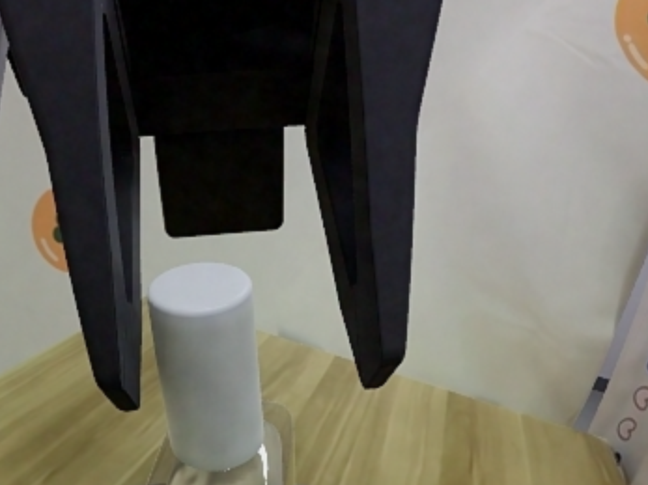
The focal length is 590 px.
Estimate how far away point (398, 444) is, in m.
0.533
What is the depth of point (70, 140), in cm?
7.1
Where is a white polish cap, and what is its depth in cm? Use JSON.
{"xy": [211, 297], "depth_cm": 7.9}
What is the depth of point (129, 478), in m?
0.401
